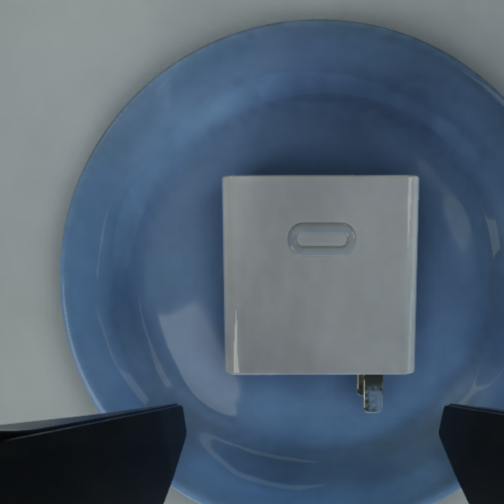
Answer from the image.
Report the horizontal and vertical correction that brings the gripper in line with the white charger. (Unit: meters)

left by 0.003 / up by 0.042

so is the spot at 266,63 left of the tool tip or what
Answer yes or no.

Yes

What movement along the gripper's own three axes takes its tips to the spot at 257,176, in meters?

left by 0.016 / up by 0.064 / forward by 0.029

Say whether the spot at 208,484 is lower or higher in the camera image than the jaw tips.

Lower

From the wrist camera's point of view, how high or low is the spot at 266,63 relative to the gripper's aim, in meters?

up by 0.095

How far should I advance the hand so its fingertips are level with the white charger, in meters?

0.021

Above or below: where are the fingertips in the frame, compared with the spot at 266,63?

Below

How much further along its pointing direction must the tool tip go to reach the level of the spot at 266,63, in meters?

0.059

